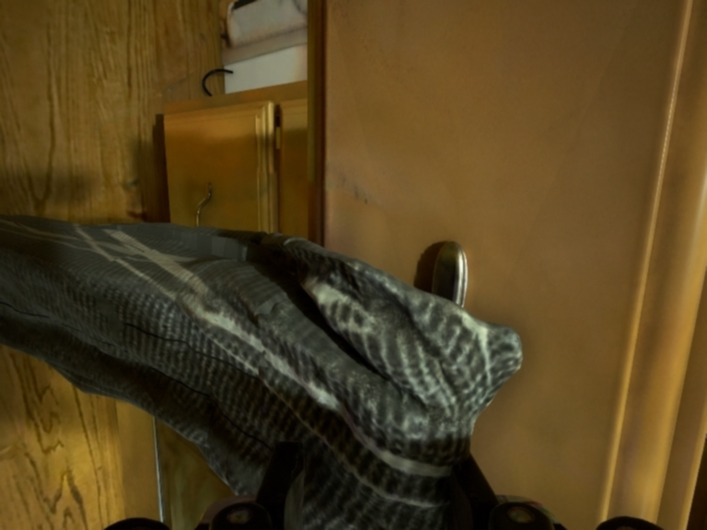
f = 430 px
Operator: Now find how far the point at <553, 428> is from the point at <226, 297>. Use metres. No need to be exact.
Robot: 0.11 m.
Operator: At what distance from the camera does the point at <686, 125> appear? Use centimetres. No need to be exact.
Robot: 9 cm.
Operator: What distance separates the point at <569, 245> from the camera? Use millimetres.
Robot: 111 mm.
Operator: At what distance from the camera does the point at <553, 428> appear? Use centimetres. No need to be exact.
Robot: 12 cm.
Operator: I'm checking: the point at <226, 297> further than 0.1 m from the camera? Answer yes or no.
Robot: Yes.
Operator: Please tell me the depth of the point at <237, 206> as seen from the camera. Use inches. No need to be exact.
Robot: 24 in.
